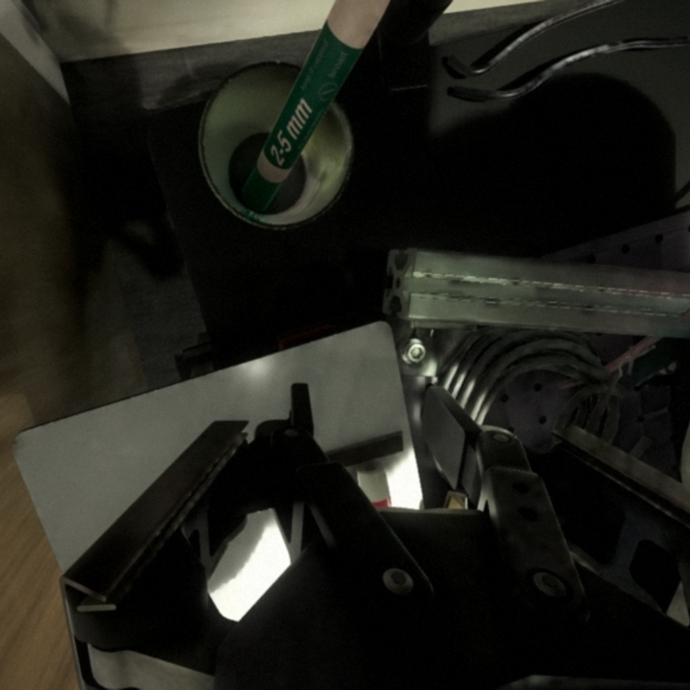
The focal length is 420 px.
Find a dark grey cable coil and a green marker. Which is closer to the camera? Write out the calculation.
Dark grey cable coil: at (602, 403), depth ≈ 27.0 cm
Green marker: at (312, 83), depth ≈ 16.7 cm
Compare the depths: 16.7 < 27.0
Answer: green marker
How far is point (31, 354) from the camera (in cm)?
55.8
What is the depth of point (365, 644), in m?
0.066
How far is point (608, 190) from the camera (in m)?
0.281
